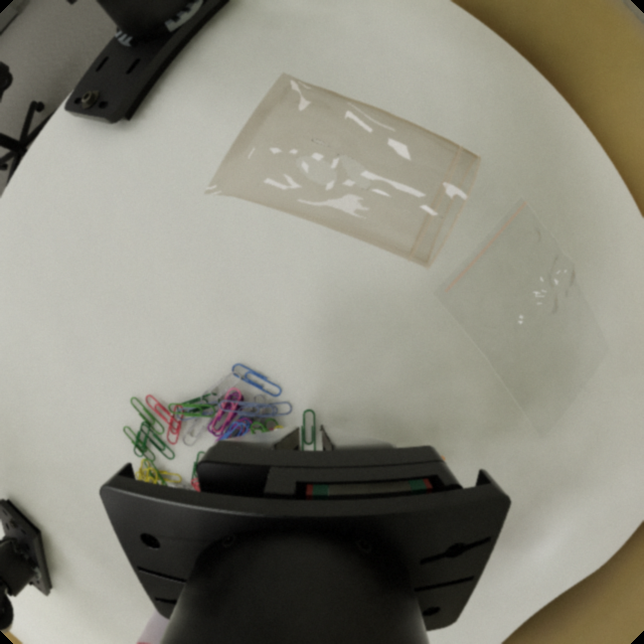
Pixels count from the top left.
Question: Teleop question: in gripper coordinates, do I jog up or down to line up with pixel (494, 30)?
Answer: up

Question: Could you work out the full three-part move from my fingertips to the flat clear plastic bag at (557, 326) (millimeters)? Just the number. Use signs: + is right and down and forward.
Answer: (+166, -56, +16)

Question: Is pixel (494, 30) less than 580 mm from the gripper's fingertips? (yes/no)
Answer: yes

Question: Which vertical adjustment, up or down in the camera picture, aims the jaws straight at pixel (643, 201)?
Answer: up

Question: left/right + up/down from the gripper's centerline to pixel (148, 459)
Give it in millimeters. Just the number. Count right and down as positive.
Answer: (-113, +34)

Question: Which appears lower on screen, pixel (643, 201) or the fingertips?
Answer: the fingertips

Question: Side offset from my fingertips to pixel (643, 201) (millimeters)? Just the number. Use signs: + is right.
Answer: +297

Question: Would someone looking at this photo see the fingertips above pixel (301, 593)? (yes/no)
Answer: yes

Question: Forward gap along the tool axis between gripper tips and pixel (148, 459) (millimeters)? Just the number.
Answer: 12

